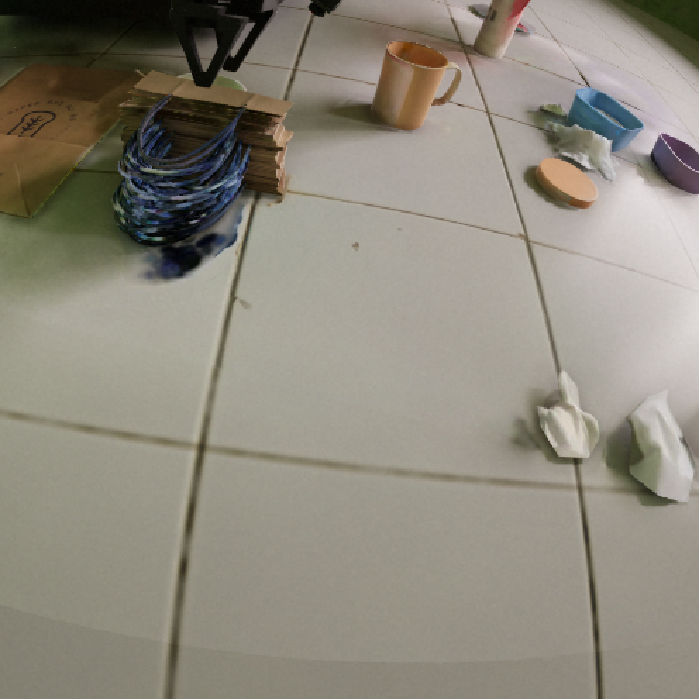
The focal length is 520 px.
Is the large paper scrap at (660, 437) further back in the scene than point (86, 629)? Yes.
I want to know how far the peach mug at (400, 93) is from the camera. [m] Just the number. 0.605
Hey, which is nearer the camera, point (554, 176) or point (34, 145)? point (34, 145)
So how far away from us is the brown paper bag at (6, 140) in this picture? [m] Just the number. 0.502
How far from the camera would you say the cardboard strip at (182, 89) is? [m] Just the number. 0.459
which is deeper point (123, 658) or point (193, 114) point (193, 114)
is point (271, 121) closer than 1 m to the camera Yes.
